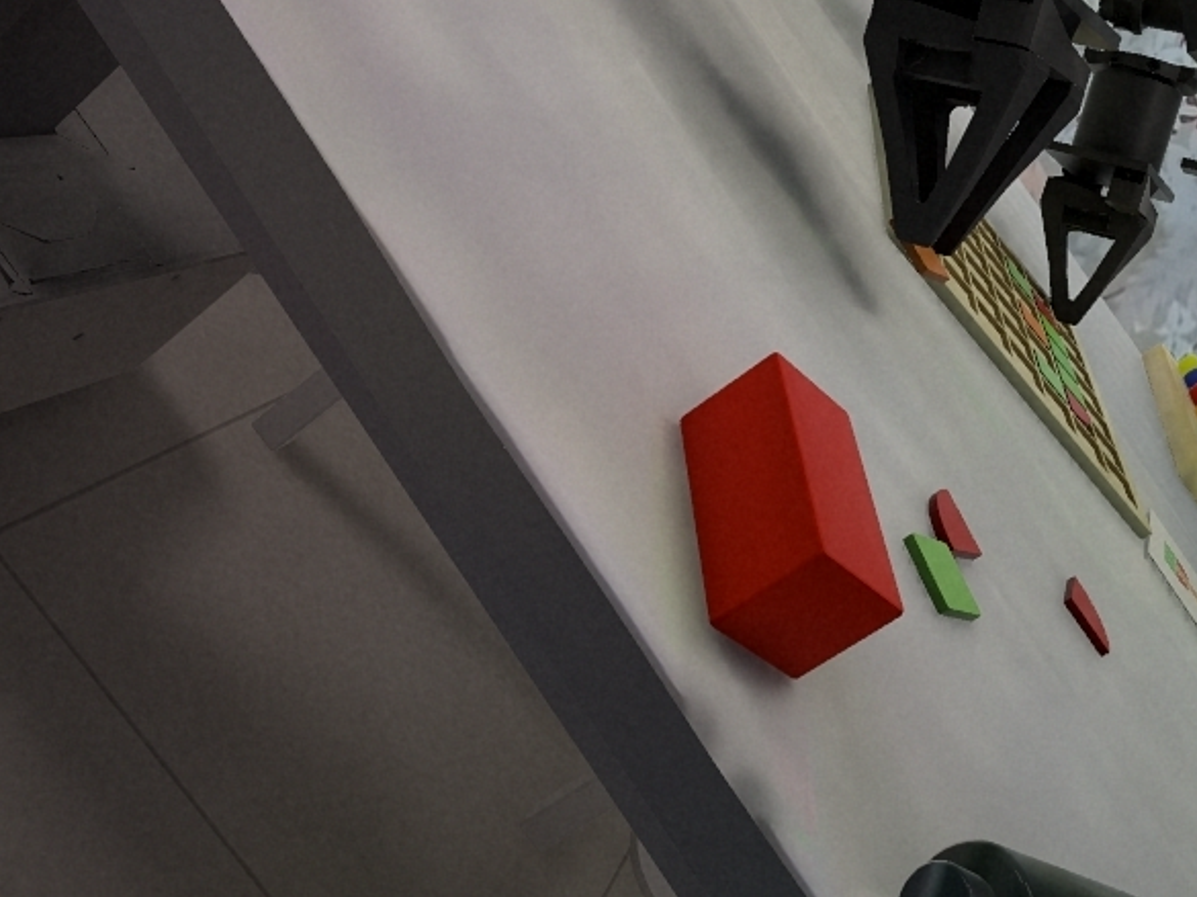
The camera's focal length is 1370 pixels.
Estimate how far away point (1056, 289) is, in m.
0.854
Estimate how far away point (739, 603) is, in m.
0.270
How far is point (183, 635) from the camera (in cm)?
113.2
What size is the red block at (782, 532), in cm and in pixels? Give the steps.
Physical size: about 6.7 cm
Endpoints: (739, 377), (820, 665)
Apparent size = sqrt((820 - 739)^2 + (665 - 377)^2) = 299 px
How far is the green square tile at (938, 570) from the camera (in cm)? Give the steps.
Physical size: about 2.7 cm
Endpoints: (920, 534), (963, 620)
Apparent size = sqrt((963 - 920)^2 + (620 - 534)^2) = 96 px
Depth = focal length * physical size / apparent size = 1370 * 2.7 / 96 = 38.5 cm
